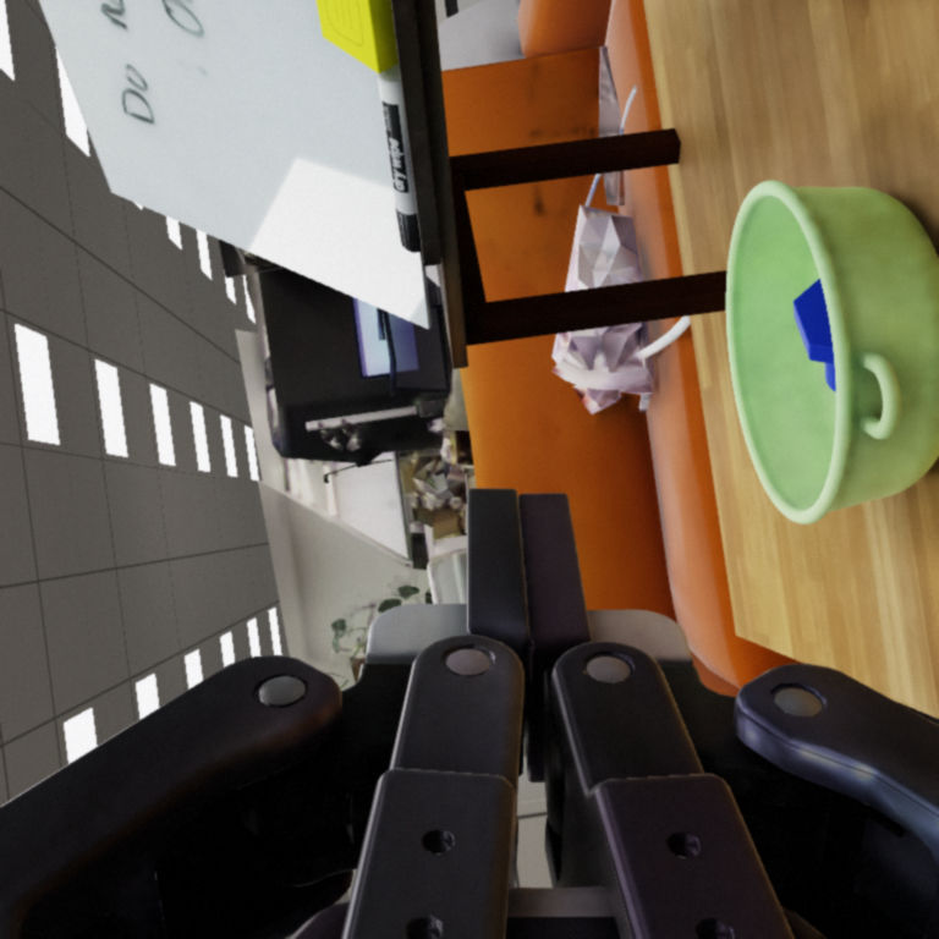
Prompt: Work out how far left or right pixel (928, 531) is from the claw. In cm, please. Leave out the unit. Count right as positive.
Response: 20.0

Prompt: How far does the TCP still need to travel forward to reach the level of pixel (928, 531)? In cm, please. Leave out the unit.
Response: 29.8

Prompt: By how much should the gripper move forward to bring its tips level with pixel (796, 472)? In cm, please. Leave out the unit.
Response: 35.6

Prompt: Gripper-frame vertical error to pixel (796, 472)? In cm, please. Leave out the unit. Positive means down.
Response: 16.2

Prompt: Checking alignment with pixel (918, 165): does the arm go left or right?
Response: right

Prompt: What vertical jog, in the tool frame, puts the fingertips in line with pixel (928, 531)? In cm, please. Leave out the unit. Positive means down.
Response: 16.3

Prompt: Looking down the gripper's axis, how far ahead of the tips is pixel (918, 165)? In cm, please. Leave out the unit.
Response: 33.1

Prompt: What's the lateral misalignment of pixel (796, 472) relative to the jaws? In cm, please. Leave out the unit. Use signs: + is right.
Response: 15.6

